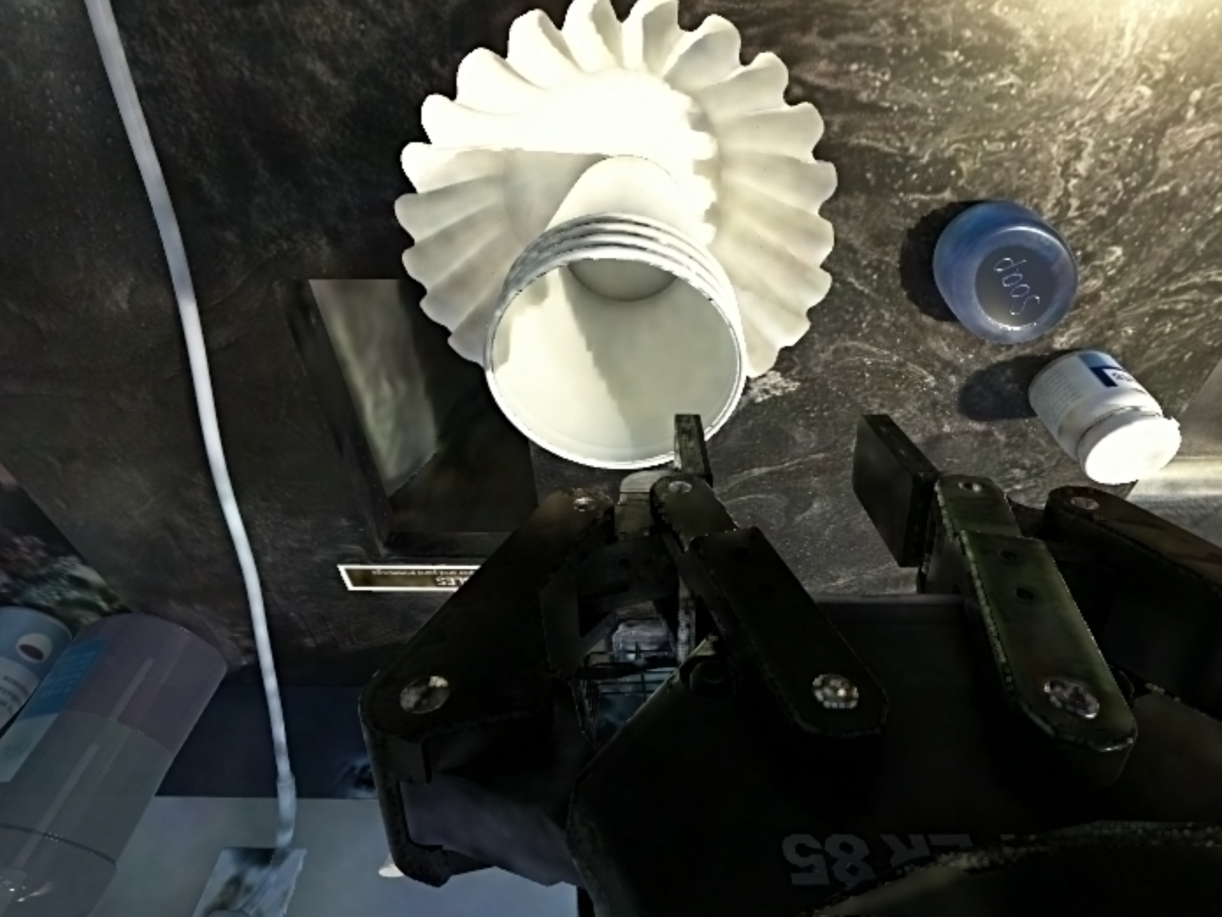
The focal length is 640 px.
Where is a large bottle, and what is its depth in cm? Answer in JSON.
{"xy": [51, 777], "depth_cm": 45.1}
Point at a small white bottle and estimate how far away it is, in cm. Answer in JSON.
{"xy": [1098, 382], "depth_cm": 34.2}
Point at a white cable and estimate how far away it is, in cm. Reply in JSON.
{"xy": [115, 55], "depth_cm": 25.8}
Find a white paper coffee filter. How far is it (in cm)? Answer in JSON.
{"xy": [527, 151], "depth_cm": 30.0}
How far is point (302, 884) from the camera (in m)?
0.514
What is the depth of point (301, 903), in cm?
50.4
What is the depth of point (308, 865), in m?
0.524
